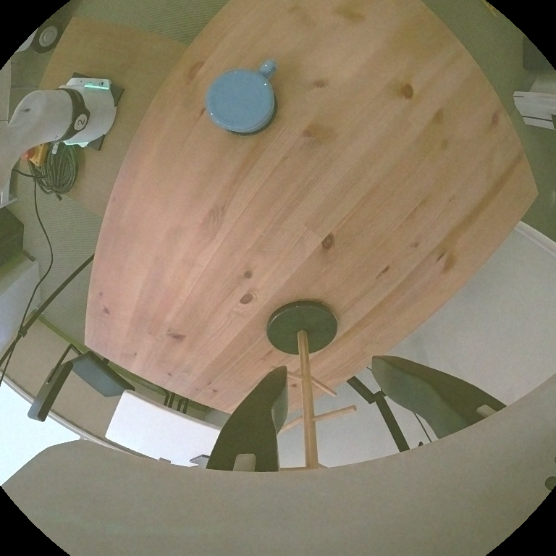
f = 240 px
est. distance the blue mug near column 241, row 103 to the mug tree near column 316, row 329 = 17.1 inches
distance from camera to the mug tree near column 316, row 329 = 19.7 inches
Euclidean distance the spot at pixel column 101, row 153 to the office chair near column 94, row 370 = 53.0 inches
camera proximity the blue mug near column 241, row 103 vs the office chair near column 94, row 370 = The blue mug
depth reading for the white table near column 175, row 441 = 38.3 inches
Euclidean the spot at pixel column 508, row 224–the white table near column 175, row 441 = 62.6 inches
